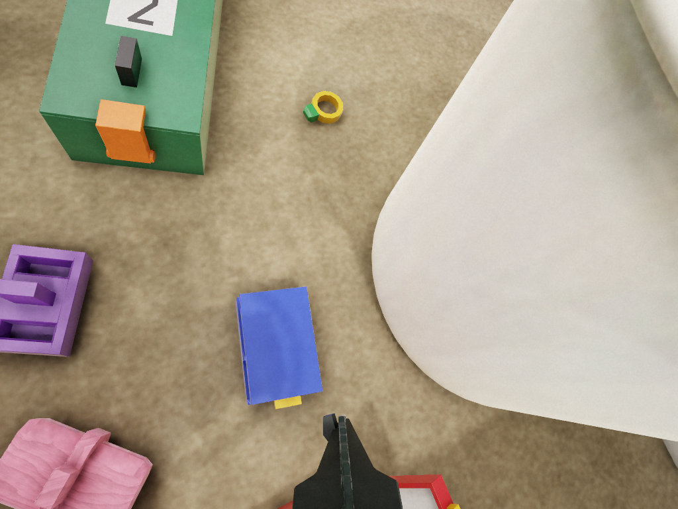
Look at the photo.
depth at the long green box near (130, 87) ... 0.261 m
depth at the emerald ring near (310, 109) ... 0.347 m
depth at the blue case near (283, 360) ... 0.259 m
